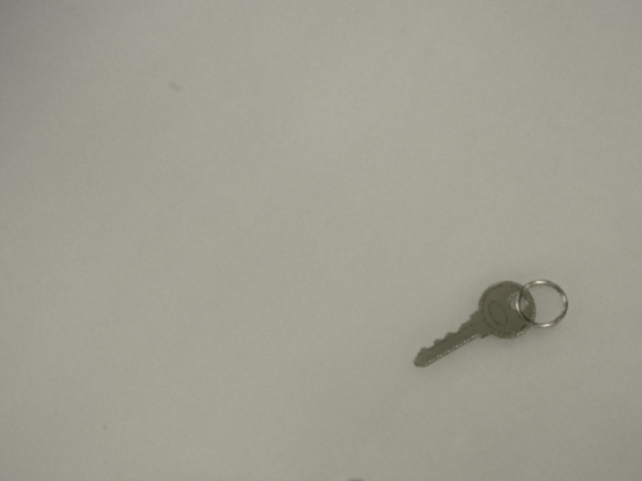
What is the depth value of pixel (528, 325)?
Estimated at 35.7 centimeters.

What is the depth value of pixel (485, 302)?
Estimated at 36.3 centimeters.

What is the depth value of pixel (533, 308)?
Estimated at 35.9 centimeters.

